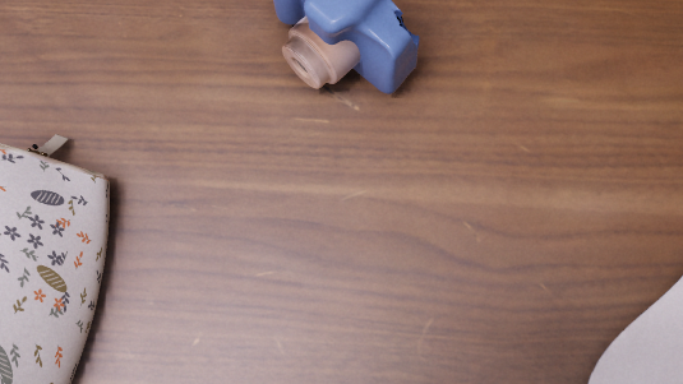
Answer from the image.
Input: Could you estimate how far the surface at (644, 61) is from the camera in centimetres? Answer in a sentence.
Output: From the viewpoint of this photo, the surface at (644, 61) is 40.3 centimeters away.
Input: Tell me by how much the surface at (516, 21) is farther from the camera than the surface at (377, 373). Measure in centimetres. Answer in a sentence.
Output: Relative to the surface at (377, 373), the surface at (516, 21) is further back by 5.8 centimeters.
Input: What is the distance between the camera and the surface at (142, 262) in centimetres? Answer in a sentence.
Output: As far as I can tell, the surface at (142, 262) is 37.2 centimeters from the camera.
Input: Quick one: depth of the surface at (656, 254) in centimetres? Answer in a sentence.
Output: From where the picture was taken, the surface at (656, 254) is about 37.0 centimeters away.
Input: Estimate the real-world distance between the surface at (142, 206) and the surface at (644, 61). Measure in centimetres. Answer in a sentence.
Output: Measured in 3D, the distance from the surface at (142, 206) to the surface at (644, 61) is 27.8 centimeters.
